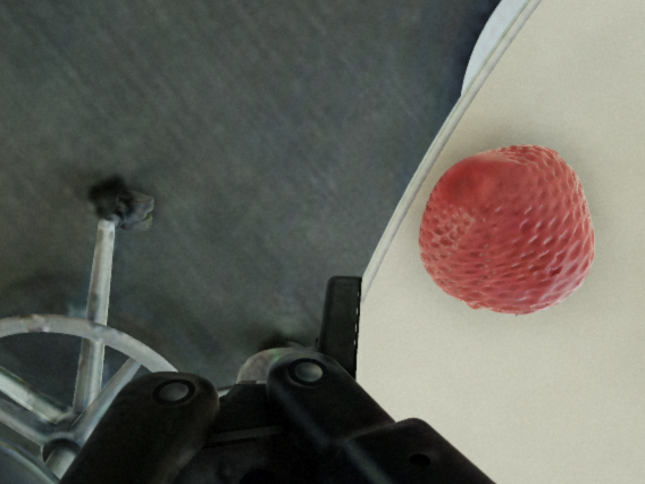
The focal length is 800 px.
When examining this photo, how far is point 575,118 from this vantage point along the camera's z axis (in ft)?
0.736

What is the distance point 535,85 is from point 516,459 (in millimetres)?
125

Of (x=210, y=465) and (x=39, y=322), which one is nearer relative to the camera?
(x=210, y=465)

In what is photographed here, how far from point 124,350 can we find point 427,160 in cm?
103.4

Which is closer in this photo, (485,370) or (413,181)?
(413,181)

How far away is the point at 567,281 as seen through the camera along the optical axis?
7.58 inches

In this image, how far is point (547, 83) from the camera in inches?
8.71

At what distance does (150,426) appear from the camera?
0.105m

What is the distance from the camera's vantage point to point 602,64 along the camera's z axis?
21.8 centimetres

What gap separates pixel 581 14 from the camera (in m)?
0.214

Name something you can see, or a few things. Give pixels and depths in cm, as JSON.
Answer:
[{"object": "small red fruit", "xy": [538, 231], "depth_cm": 18.6}, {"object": "chair", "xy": [19, 482], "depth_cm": 88.6}]

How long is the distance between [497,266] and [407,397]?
3.28 inches

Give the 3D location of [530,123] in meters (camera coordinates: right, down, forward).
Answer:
(0.059, -0.034, 0.226)

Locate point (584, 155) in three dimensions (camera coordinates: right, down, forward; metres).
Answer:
(0.075, -0.025, 0.228)

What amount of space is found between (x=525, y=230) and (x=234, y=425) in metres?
0.099

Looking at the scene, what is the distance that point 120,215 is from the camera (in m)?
1.307

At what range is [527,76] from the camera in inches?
8.70

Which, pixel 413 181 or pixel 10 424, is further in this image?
pixel 10 424
